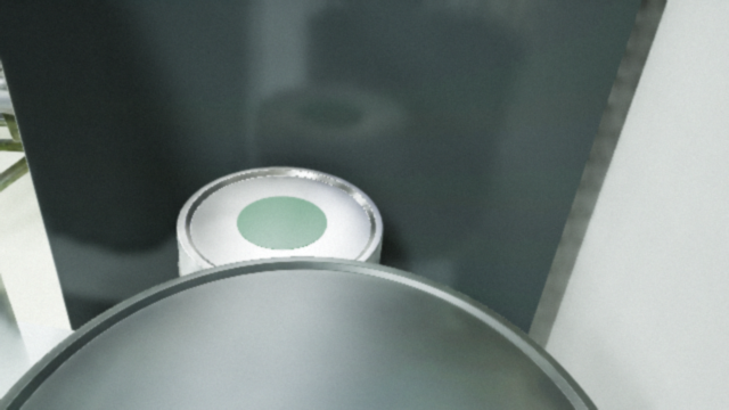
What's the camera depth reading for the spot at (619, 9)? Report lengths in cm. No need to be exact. 25 cm
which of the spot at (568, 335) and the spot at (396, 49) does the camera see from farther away the spot at (568, 335)
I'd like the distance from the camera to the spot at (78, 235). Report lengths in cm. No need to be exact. 36 cm
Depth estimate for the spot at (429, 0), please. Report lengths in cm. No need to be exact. 26 cm
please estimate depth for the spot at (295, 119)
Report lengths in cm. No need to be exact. 30 cm
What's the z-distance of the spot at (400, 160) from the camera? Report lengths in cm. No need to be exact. 31 cm
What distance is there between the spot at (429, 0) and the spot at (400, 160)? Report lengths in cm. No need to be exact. 8 cm
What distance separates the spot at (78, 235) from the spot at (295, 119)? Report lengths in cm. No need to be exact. 17 cm
